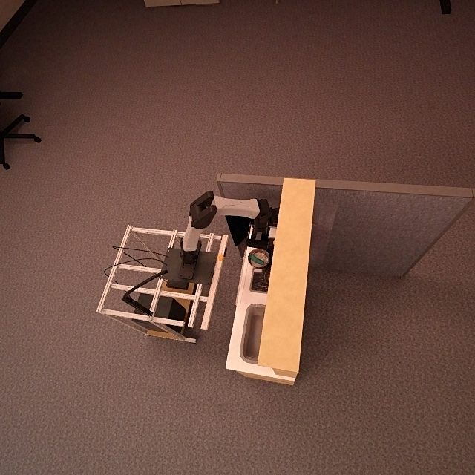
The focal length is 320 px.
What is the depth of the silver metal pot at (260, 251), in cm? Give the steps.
Real size ≈ 9.9 cm
Opposite edges: (247, 259), (269, 259)
Size in pixels = 269 − 247 = 22 px
Depth = focal length × real size / size in pixels = 320 × 9.9 / 22 = 144.0 cm
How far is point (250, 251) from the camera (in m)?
1.473
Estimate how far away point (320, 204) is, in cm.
145.0
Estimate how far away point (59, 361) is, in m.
2.067
